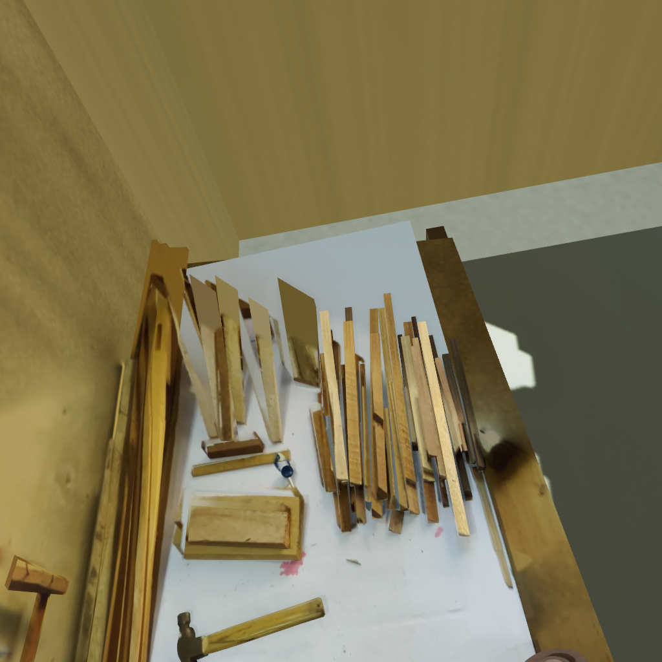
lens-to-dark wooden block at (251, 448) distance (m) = 1.025
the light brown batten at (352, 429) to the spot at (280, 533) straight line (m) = 0.243
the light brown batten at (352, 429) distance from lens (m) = 1.008
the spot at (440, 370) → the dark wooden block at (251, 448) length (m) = 0.435
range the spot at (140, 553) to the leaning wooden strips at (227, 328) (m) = 0.485
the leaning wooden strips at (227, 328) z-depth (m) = 1.121
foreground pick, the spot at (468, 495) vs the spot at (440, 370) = spot at (468, 495)
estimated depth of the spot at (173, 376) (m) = 1.180
